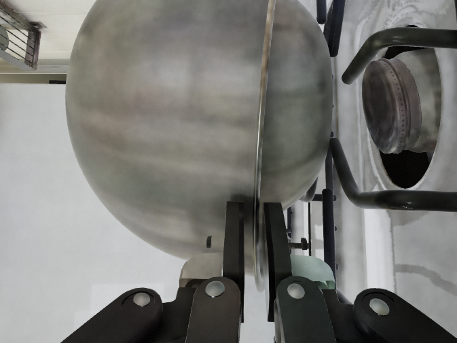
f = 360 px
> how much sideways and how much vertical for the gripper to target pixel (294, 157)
0.021 metres to the right, 0.006 metres up.
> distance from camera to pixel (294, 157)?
0.173 metres.
